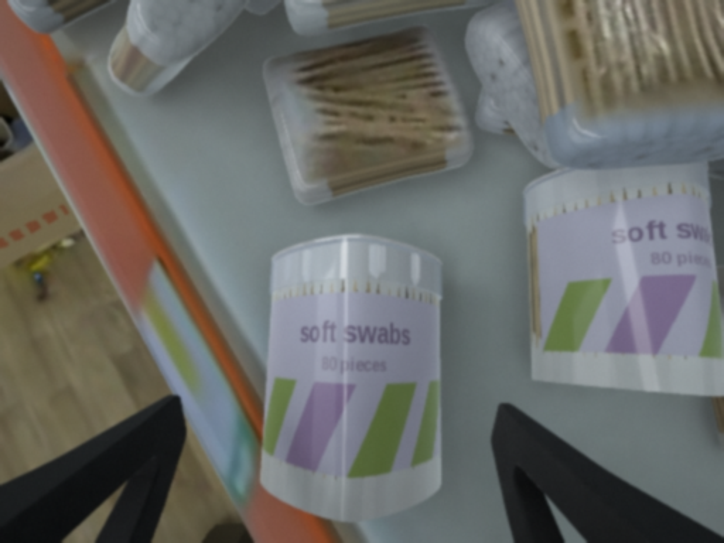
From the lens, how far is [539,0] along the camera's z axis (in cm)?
11.4

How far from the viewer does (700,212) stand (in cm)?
12.0

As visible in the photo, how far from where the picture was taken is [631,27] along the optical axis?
105 mm

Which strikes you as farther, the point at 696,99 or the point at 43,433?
the point at 43,433

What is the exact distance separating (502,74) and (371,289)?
0.299 feet

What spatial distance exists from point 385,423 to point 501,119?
0.416 feet

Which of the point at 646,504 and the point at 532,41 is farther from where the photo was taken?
the point at 532,41

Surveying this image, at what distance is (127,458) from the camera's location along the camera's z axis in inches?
3.10

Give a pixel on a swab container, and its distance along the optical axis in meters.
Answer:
(649, 331), 0.115 meters

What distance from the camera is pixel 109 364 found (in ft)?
3.667

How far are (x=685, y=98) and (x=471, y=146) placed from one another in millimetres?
69

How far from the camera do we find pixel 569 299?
0.436 ft

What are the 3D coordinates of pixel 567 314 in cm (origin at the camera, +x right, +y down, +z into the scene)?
(6.9, 1.4, 13.2)

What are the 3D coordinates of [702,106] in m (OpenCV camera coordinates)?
(0.085, -0.041, 0.099)

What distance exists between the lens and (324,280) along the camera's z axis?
115mm

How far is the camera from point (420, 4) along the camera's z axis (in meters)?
0.133

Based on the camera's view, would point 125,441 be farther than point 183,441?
No

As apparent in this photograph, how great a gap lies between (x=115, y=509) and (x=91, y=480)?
0.93 inches
